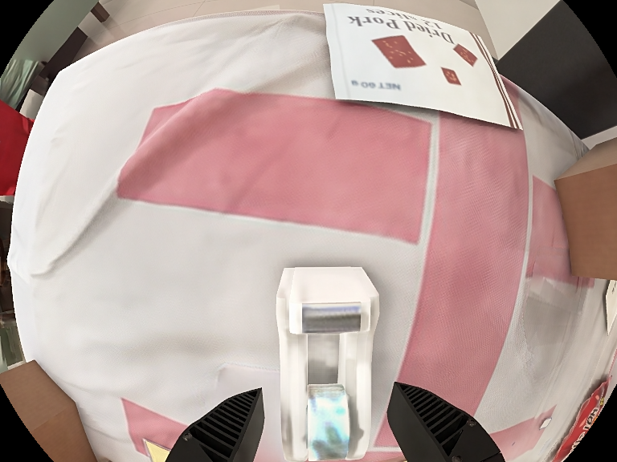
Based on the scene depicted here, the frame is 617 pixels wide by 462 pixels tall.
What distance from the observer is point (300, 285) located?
0.341 ft

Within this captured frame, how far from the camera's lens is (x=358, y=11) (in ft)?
0.45

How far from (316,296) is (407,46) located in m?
0.19

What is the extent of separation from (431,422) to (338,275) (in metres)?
0.08

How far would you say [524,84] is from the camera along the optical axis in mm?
196

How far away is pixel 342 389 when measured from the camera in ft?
0.32

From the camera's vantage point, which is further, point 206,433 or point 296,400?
point 296,400

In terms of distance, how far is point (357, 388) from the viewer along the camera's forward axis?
0.09 m

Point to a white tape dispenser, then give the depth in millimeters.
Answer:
(328, 307), 83 millimeters

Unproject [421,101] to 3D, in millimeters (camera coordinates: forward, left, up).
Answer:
(133, -77, 89)

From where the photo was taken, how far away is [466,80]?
0.13 metres

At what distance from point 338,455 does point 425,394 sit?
0.164ft

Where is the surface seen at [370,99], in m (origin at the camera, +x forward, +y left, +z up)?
(0.135, -0.041, 0.086)

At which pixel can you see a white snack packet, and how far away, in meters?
(455,83), 0.131 meters

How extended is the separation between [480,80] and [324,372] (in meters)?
0.25

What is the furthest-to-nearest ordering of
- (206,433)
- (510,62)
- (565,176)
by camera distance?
(510,62), (565,176), (206,433)

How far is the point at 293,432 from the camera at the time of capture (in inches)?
3.29

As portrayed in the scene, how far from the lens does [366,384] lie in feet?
0.31

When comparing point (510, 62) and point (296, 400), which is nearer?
point (296, 400)
